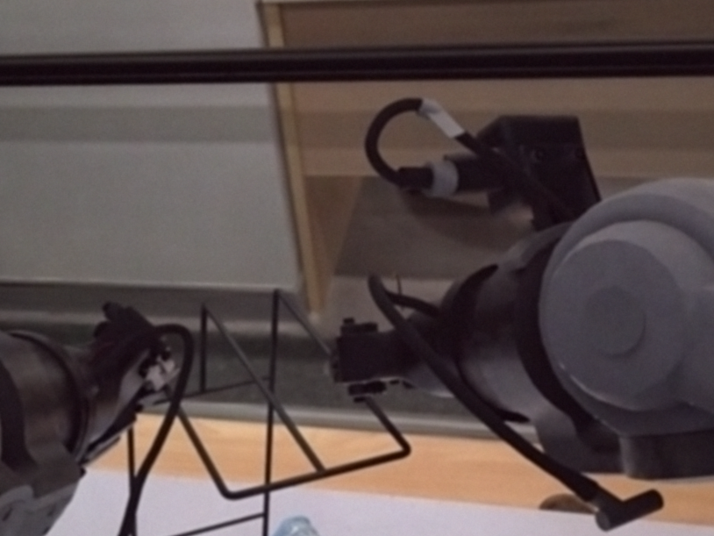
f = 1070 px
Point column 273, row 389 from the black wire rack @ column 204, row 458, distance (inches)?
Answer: about 8.1 inches
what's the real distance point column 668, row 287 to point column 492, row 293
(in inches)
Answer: about 4.1 inches
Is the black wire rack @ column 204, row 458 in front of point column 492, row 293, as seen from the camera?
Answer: no
